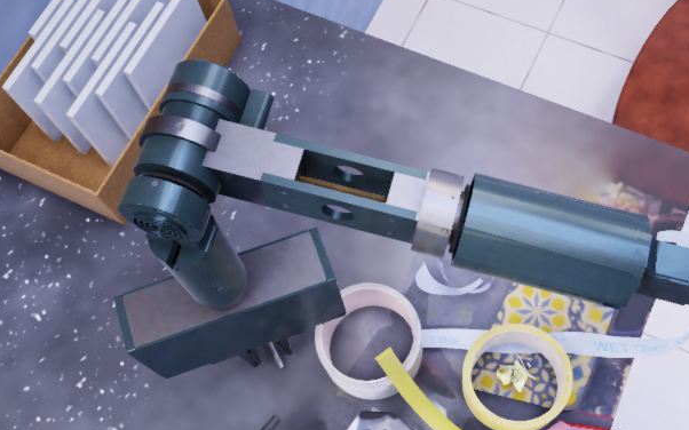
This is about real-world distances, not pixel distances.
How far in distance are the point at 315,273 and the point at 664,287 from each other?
0.233 metres

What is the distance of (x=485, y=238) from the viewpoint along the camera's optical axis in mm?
391

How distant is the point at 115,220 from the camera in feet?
2.528

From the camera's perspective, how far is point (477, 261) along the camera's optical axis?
0.399m

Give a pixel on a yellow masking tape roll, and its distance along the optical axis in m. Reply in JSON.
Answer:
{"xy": [537, 335], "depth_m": 0.626}

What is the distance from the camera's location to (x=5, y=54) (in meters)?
0.851

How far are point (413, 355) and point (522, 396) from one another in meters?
0.108

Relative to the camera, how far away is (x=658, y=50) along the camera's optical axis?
1.431m

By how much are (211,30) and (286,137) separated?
1.315ft

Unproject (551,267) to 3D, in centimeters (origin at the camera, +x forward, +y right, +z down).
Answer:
(39.1, 10.7, 2.7)

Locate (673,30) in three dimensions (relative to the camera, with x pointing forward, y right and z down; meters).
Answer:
(1.446, 0.624, -0.349)

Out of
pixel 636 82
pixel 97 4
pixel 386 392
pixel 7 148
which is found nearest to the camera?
pixel 386 392

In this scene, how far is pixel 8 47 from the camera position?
0.852 metres

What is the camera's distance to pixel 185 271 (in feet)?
1.468

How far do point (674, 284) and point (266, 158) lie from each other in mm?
224

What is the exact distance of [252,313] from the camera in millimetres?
534

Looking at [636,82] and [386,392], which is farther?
[636,82]

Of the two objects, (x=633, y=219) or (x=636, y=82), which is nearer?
(x=633, y=219)
